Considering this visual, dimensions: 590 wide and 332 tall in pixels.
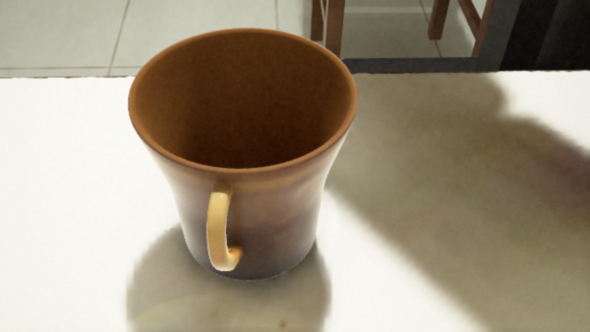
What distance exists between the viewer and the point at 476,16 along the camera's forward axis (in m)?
1.393

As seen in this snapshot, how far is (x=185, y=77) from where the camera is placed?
0.868 feet

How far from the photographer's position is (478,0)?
74.34 inches

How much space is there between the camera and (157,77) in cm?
25.1

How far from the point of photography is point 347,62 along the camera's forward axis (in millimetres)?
1236

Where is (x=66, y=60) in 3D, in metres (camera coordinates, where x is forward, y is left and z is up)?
(1.622, 0.622, 0.288)

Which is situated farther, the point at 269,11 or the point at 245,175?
the point at 269,11

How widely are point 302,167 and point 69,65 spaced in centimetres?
154.8

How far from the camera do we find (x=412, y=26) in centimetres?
177.6

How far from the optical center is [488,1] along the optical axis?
4.164ft

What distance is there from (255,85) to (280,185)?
0.078 metres

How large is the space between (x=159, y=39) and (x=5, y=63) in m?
0.414

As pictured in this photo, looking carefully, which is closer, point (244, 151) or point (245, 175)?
point (245, 175)

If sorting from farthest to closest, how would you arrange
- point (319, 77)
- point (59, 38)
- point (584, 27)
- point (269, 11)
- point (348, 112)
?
point (269, 11) → point (59, 38) → point (584, 27) → point (319, 77) → point (348, 112)

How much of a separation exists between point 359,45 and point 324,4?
308 millimetres

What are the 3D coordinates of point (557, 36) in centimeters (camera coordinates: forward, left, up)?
(87.5, -38.5, 19.0)

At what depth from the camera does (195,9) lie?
1815mm
